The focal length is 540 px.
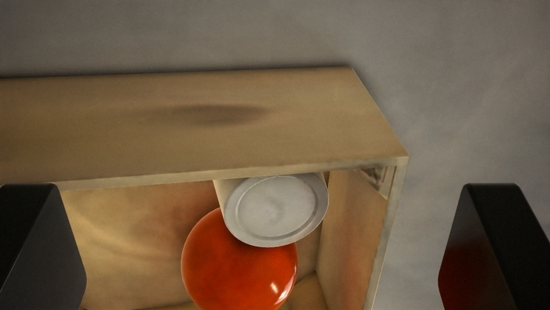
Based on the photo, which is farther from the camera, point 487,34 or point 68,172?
point 487,34

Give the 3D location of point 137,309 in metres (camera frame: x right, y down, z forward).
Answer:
(-0.068, 0.076, 0.269)

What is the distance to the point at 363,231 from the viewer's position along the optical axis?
0.664 ft

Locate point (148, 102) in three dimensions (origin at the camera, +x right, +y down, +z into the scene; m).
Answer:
(-0.043, -0.018, 0.184)

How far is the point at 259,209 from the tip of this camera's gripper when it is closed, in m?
0.10

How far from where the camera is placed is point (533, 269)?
61 millimetres

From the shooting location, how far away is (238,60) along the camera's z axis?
20.6 cm

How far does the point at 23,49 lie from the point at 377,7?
12.9 cm

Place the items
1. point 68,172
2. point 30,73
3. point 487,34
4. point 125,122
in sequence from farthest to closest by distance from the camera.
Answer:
point 487,34 > point 30,73 > point 125,122 > point 68,172

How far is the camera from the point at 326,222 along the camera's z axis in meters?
0.25

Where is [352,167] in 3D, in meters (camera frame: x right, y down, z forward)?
(0.024, 0.004, 0.165)

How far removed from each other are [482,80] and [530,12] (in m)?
0.03

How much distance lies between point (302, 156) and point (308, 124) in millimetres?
18

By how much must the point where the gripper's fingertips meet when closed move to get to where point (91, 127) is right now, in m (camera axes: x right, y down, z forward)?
(-0.056, -0.018, 0.086)

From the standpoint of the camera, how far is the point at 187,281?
8.45 inches

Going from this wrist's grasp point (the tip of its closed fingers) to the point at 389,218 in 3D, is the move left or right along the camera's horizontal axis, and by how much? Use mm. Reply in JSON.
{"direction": "right", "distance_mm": 40}

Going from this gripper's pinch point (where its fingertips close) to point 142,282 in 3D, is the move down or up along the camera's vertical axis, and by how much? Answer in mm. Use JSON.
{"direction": "down", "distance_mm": 52}

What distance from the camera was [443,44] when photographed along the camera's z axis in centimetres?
21.9

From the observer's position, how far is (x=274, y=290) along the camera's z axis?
0.21m

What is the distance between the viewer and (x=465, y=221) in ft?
0.24

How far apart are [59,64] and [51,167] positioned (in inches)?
2.24

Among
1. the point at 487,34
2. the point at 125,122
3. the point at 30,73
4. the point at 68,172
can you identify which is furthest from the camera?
the point at 487,34

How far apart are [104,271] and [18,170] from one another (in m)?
0.11

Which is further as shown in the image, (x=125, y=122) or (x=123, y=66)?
(x=123, y=66)

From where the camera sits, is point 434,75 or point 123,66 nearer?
point 123,66

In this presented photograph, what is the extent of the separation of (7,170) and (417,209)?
191 mm

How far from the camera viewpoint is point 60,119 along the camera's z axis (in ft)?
0.57
